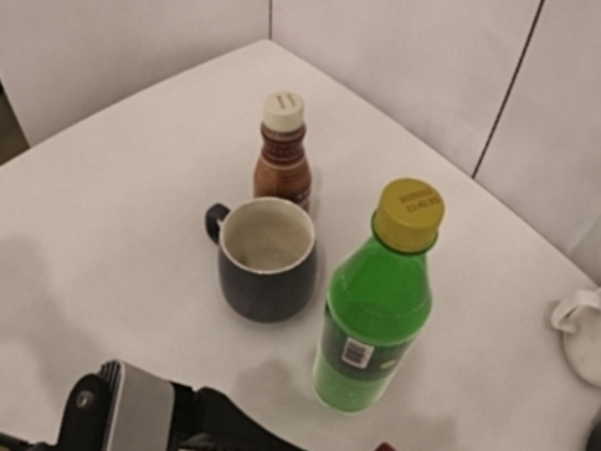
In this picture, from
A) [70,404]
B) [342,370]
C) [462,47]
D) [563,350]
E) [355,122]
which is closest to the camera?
[70,404]

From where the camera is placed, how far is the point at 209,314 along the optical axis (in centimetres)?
43.7

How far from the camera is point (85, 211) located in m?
0.51

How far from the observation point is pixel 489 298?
0.46 m

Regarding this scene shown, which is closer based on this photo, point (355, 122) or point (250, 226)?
point (250, 226)

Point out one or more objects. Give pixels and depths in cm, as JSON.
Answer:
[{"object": "green soda bottle", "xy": [375, 296], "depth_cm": 23.7}, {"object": "white mug", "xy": [595, 352], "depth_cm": 37.6}, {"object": "dark gray mug", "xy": [251, 256], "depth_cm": 47.0}]

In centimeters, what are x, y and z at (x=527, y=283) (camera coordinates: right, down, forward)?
(24.5, 6.0, 47.2)

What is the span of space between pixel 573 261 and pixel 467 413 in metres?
0.24

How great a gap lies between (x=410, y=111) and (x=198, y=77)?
0.31 meters

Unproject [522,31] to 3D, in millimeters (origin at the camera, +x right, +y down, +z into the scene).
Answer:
(218, -193, 410)

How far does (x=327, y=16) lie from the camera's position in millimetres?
618

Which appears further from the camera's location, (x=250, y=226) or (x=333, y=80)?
(x=333, y=80)

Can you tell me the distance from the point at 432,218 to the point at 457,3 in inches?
14.13

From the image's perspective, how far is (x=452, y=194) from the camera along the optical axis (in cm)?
54.6

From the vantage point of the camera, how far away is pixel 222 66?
691 mm

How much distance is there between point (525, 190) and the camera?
19.93 inches

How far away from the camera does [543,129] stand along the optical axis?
1.472ft

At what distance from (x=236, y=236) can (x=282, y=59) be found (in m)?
0.38
